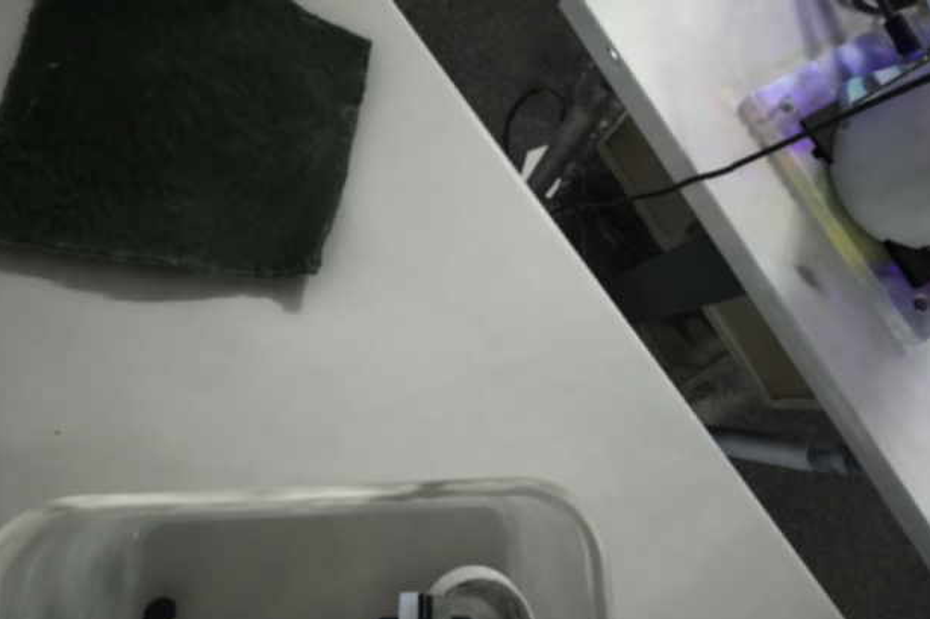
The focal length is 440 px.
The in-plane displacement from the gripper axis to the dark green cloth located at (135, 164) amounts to 0.114 meters left and 0.123 meters up.
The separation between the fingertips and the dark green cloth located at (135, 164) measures 0.190 meters.
